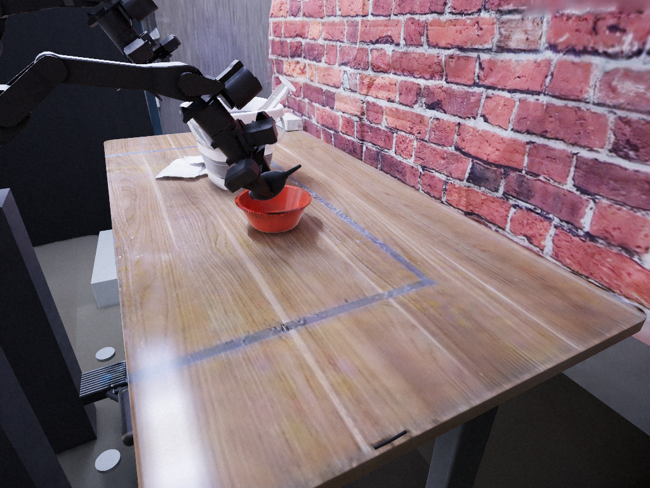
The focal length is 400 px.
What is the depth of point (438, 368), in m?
0.530
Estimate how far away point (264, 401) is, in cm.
48.1
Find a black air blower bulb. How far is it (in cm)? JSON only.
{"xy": [277, 177], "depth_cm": 78.9}
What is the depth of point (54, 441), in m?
1.312
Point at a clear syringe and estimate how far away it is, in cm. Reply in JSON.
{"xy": [285, 89], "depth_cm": 100.0}
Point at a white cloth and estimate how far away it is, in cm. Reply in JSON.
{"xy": [176, 169], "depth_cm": 118.7}
